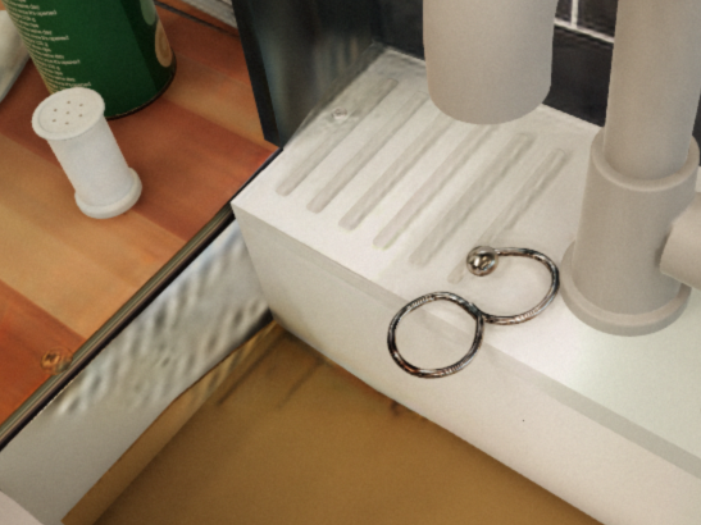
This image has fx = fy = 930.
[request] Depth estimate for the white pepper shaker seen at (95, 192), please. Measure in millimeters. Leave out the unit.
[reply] 406
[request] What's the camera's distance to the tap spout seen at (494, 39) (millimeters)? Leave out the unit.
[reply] 178
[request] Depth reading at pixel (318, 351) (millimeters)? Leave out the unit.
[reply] 476
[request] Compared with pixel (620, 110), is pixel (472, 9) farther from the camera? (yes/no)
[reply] no
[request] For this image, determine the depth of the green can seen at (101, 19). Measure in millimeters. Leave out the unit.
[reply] 416
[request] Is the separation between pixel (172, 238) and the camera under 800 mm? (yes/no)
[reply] yes
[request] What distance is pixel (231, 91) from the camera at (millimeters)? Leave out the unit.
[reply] 457
